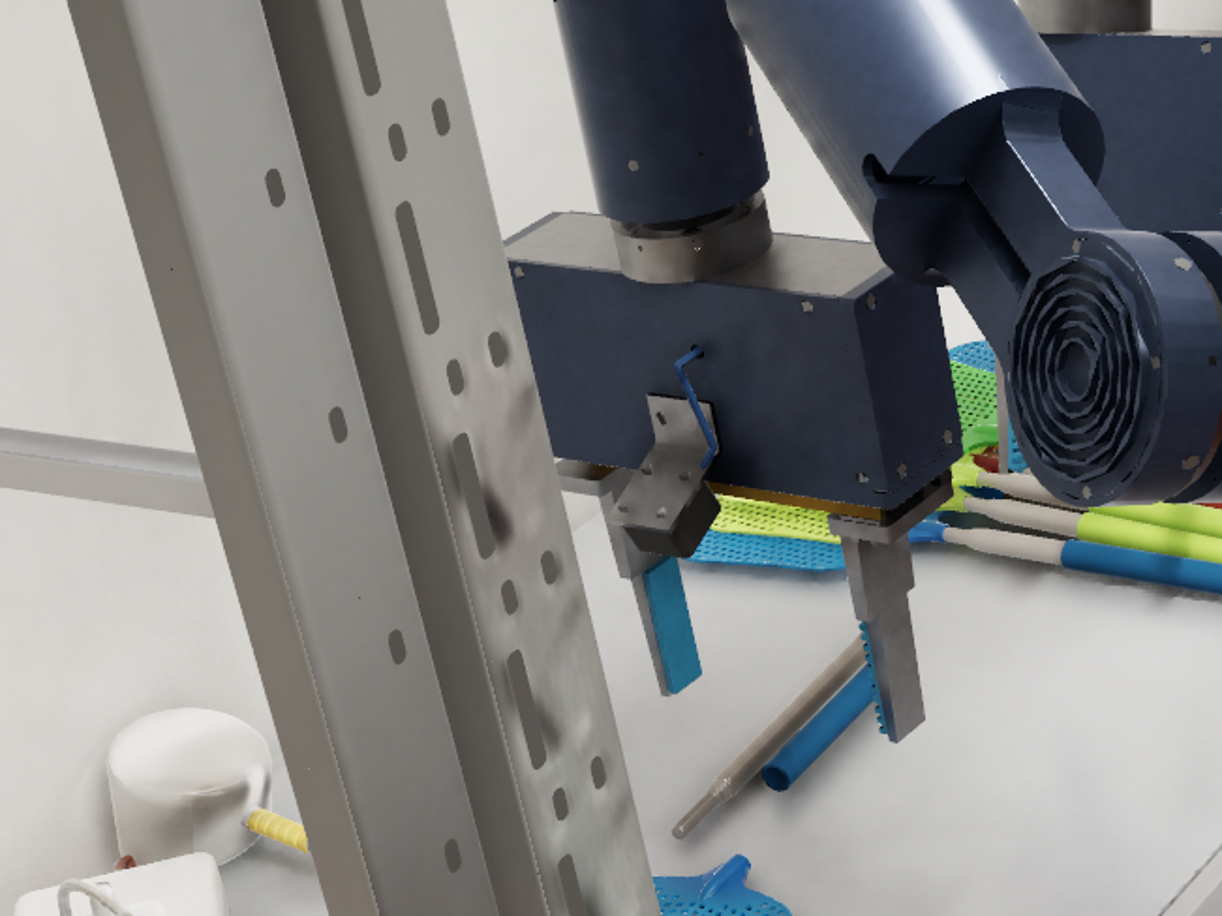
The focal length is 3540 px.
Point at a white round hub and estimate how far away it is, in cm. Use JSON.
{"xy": [201, 772], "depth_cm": 132.1}
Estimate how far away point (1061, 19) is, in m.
1.313
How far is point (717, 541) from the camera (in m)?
1.505
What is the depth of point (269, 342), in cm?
80.5
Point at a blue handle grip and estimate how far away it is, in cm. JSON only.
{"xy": [855, 701], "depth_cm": 134.9}
